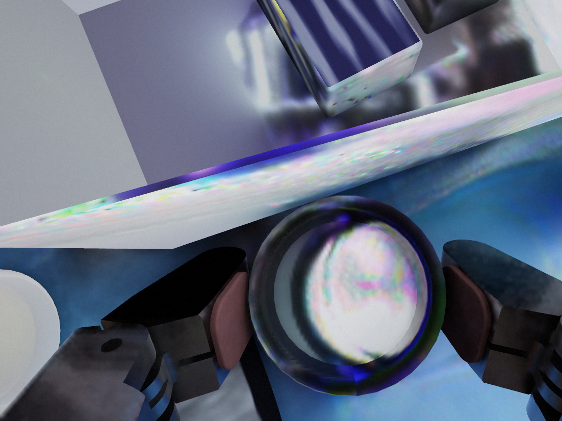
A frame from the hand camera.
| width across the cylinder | 8 centimeters |
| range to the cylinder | 13 centimeters |
